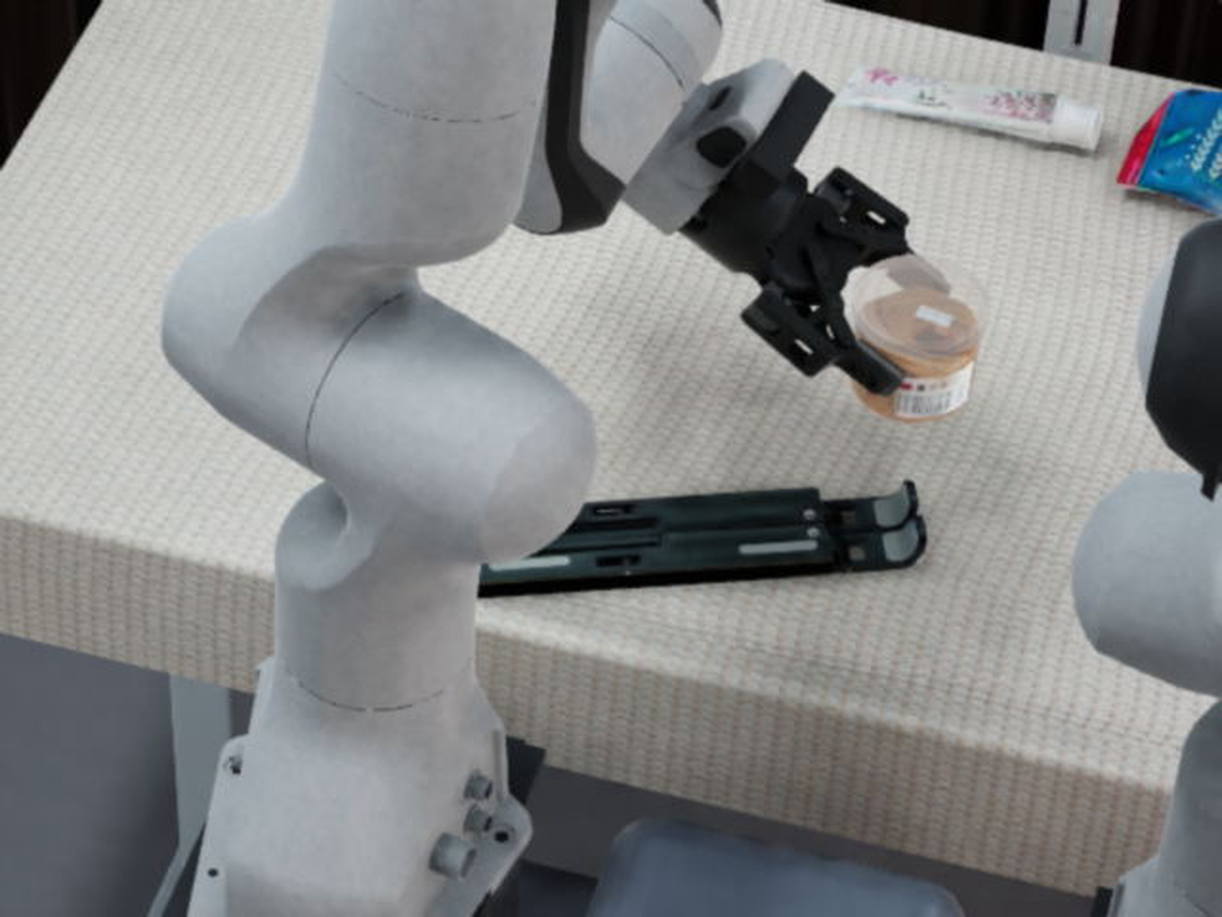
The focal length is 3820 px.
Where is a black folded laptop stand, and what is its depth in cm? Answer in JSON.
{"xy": [629, 541], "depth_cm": 235.1}
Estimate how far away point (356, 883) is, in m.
2.085
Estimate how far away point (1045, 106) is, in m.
2.629
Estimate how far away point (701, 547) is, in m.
2.347
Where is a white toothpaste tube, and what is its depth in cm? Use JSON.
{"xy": [997, 106], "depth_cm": 263.9}
